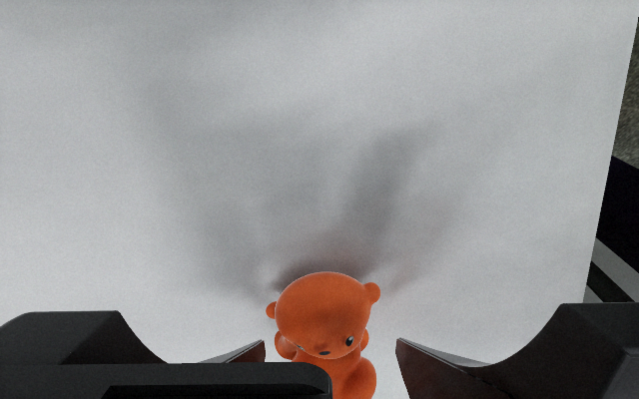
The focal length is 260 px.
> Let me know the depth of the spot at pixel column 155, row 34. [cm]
7.5 centimetres.
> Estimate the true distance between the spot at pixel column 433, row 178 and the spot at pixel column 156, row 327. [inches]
8.1 inches.
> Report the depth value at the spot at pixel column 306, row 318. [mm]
120 millimetres.
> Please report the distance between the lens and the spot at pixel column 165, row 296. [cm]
15.8 centimetres.
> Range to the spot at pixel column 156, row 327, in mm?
182 millimetres.
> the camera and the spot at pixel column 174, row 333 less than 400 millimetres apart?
Yes.
